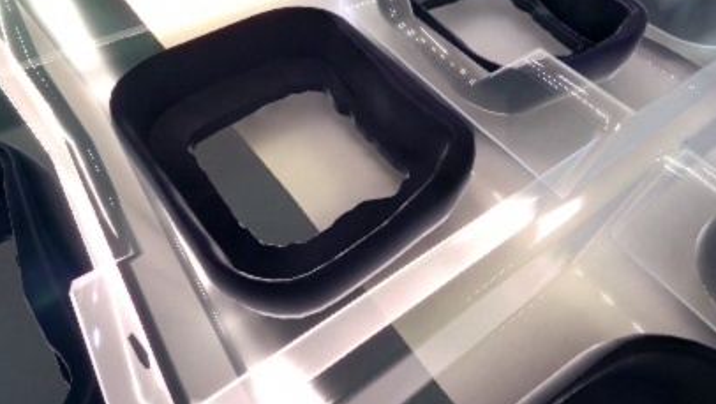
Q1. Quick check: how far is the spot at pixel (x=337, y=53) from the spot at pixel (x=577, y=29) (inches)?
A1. Approximately 2.3 in.

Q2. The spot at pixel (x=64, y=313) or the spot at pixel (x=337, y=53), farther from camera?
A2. The spot at pixel (x=337, y=53).

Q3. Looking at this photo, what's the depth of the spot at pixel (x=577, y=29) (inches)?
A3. Approximately 3.6 in.

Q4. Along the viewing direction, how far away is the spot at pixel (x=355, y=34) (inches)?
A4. Approximately 2.9 in.

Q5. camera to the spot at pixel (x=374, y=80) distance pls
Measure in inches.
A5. Approximately 2.8 in.

